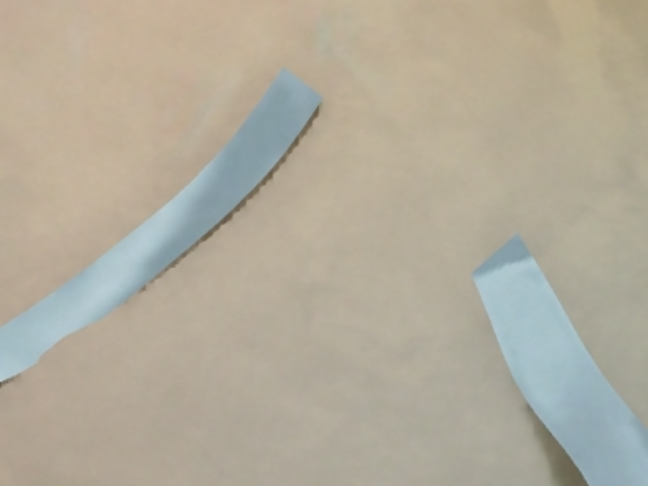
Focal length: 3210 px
> I'd like to know which is nearer the camera: the surface at (x=590, y=371) or the surface at (x=189, y=194).
1. the surface at (x=189, y=194)
2. the surface at (x=590, y=371)
2
> Is the thin grey strip at (x=32, y=329) less than 28 centimetres away from where the picture was taken?
1. No
2. Yes
1
> Seen from the camera, which is farther off, the surface at (x=543, y=341) or the surface at (x=278, y=146)?
1. the surface at (x=543, y=341)
2. the surface at (x=278, y=146)
2
> Please tell me the depth of the surface at (x=245, y=161) as seen from the camera.
1. 119.1 centimetres
2. 13.8 centimetres
3. 58.0 centimetres
4. 28.2 centimetres
3
> is the surface at (x=538, y=367) closer than 80 centimetres to the camera
1. No
2. Yes
2
> From where this photo was taken, how far away is the surface at (x=529, y=308)?
1. 50.6 centimetres
2. 74.6 centimetres
1
